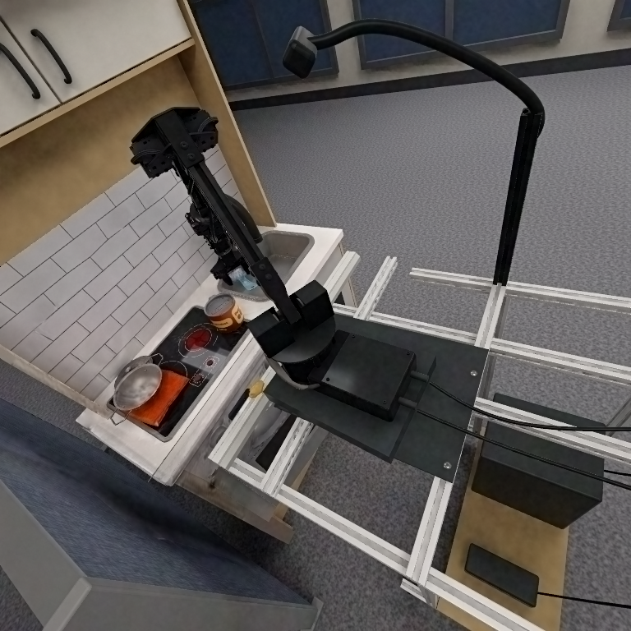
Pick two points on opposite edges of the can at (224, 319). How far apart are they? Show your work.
Actual span ≈ 6.3 cm
Opposite edges: (215, 326), (241, 310)
Span in pixels = √((241 - 215)² + (326 - 310)²) = 31 px
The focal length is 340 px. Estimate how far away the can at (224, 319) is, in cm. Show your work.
Distance from the camera = focal length · actual span / span in pixels = 340 · 6.3 / 31 = 69.1 cm
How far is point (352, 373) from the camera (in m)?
0.439
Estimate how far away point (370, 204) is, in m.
2.063
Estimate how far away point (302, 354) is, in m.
0.436
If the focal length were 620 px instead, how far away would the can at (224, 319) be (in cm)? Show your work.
Distance from the camera = focal length · actual span / span in pixels = 620 · 6.3 / 31 = 126.0 cm
